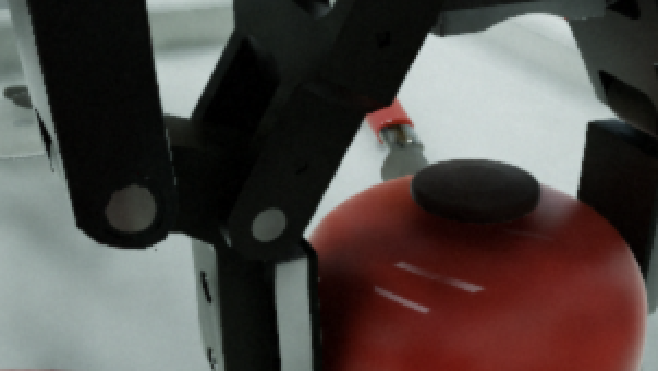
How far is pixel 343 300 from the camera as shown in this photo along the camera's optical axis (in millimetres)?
148

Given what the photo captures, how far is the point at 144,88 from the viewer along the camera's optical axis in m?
0.113

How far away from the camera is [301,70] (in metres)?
0.121

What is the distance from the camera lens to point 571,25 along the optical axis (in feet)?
0.542

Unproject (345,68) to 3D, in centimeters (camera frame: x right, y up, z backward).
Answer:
(0.2, 1.5, -11.8)

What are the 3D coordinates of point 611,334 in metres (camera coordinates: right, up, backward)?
(0.045, -0.024, -0.143)

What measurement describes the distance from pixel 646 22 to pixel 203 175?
0.072 m

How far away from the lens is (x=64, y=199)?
29.5 cm

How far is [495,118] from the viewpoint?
35.2 cm

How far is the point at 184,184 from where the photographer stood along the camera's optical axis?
12.7 centimetres

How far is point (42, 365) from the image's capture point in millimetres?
221

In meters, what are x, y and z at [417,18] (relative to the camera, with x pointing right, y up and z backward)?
(0.011, 0.022, -0.120)

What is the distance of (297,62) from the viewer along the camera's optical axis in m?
0.123
